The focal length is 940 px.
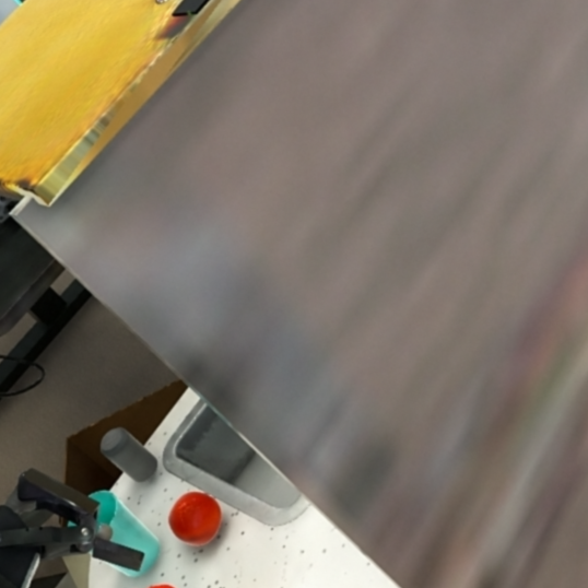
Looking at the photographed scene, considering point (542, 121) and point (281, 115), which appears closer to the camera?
point (281, 115)

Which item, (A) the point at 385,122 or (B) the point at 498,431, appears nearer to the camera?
(A) the point at 385,122

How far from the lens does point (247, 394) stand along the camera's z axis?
1.407 feet

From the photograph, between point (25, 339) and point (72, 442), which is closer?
point (72, 442)

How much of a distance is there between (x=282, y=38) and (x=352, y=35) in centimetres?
4.3

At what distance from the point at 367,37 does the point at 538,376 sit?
0.264 metres

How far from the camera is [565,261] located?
59.5cm

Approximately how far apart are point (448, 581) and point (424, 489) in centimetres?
7.4

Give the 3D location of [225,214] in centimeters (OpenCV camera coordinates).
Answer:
(-2.9, -3.4, 40.2)

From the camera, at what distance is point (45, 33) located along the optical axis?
0.444m

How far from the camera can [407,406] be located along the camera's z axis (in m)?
0.510

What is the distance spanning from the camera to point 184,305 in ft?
1.298

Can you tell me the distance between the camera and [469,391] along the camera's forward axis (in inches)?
21.55

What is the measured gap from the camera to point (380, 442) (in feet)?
1.640

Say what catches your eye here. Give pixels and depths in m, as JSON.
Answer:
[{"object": "red toy food", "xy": [202, 521], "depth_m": 0.748}, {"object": "dark grey small cylinder", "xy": [110, 448], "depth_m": 0.816}]

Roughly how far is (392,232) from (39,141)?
0.190m

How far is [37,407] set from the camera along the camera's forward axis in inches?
79.64

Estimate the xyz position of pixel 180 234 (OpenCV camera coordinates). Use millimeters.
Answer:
(-47, -25, 388)
